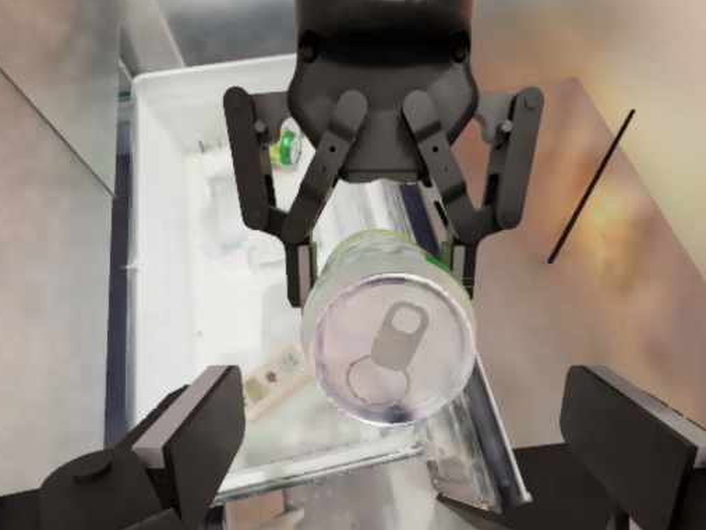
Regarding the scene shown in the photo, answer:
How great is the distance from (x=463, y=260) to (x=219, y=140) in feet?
2.499

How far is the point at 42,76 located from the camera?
1.271ft

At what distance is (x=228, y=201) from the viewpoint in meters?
0.768

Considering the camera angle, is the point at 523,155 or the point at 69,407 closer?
the point at 523,155

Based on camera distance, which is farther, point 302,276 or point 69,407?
point 69,407

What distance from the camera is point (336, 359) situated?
4.99 inches

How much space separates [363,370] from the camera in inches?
5.00

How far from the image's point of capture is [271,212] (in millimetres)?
184

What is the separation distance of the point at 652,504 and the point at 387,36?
16.8 cm

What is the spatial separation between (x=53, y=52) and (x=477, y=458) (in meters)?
0.580

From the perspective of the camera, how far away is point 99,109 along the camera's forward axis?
0.486m

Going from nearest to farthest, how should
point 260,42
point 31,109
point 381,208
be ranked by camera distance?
point 31,109 < point 381,208 < point 260,42

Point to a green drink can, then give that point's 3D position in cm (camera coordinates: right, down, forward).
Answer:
(395,304), at (1.4, 1.4, 12.2)

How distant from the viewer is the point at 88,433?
31.6 centimetres

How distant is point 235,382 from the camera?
0.304 feet

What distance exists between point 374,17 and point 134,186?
57.0cm

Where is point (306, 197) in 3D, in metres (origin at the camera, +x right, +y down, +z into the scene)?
(-0.021, -0.029, 0.177)

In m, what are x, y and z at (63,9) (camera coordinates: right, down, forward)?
(-0.317, -0.275, 0.461)
